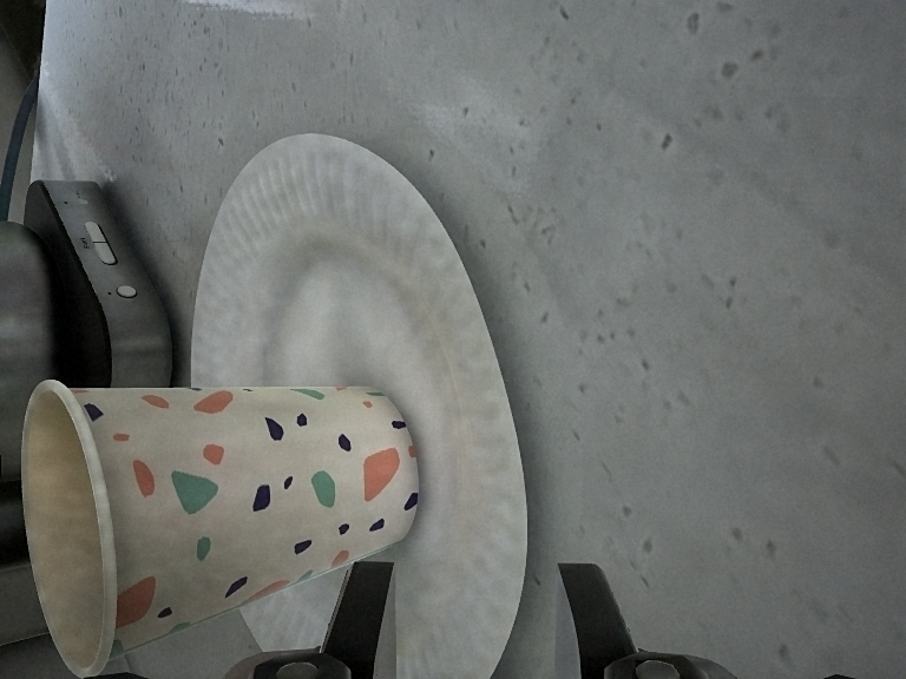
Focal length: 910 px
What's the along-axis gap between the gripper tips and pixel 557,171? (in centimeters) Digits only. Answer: 11.7
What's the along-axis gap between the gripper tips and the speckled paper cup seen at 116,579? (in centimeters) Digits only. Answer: 9.0
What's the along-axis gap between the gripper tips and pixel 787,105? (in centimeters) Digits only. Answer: 6.2
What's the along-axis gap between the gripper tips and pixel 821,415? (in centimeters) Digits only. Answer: 5.4
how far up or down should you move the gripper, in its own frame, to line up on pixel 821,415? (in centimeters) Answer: up: 2.3
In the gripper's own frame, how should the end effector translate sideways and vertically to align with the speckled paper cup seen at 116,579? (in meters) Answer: left: 0.090; down: 0.028
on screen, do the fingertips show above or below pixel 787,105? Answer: below
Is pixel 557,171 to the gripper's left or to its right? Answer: right
